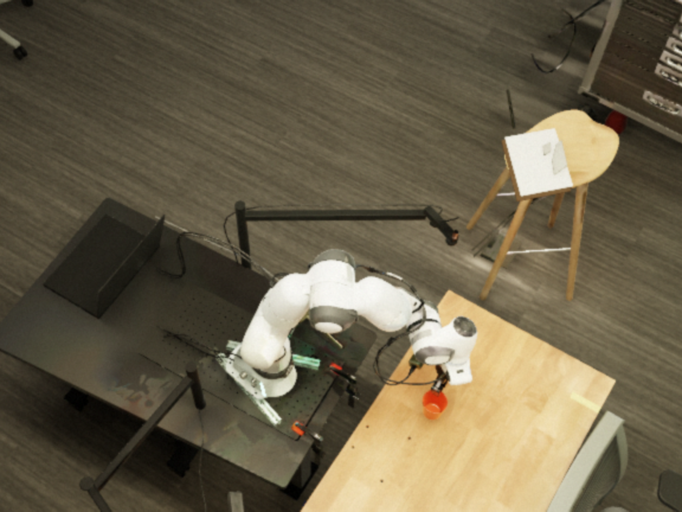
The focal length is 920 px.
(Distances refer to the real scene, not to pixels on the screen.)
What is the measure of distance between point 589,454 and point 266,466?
0.938 metres

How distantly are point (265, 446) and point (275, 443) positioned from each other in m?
0.030

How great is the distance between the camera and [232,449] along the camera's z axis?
2804 mm

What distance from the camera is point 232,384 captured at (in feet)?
9.521

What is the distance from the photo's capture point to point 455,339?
8.308ft

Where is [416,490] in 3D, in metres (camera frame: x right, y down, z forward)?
(0.223, 0.694, 2.747)

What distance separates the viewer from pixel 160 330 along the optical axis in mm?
2995

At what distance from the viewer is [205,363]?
9.638 ft

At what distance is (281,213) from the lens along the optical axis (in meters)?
2.895

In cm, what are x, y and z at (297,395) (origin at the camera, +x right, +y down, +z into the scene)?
(-13.6, 43.7, 289.1)

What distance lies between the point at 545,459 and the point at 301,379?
0.782 metres

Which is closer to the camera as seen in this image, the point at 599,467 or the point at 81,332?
the point at 599,467

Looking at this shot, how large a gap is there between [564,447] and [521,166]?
100.8 cm

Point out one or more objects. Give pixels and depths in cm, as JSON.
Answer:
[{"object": "stool", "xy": [597, 151], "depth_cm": 336.8}, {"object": "chair", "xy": [578, 487], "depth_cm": 243.9}, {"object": "white square panel", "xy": [544, 159], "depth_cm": 330.8}]

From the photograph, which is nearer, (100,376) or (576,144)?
(100,376)

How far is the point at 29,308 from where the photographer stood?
303.9 centimetres

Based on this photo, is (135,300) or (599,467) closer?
(599,467)

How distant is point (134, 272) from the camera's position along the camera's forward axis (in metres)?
3.074
